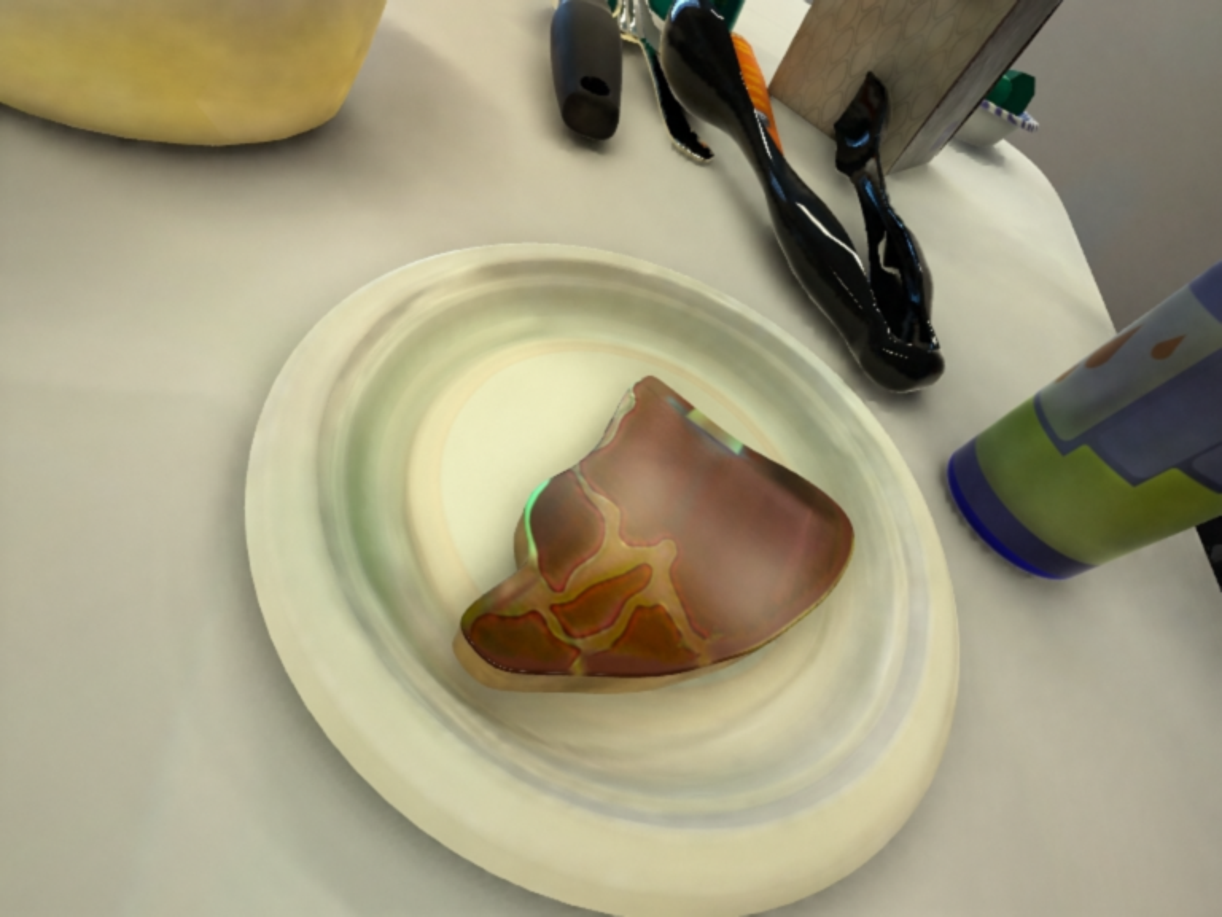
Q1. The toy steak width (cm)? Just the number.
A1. 4.9

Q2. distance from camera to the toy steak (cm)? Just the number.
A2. 9.6

